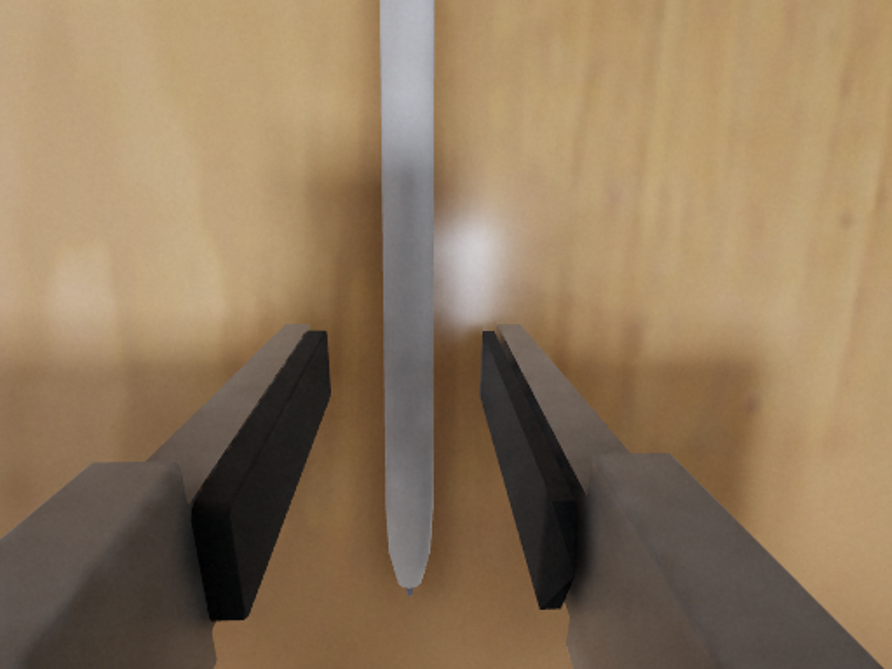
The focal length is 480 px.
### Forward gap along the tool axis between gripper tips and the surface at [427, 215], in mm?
8 millimeters

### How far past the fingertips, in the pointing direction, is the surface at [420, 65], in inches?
0.4 inches

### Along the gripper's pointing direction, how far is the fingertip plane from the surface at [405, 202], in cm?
0.6 centimeters

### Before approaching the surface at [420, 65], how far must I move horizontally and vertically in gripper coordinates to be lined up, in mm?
right: 4 millimeters, up: 48 millimeters

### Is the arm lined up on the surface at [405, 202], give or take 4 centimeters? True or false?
true

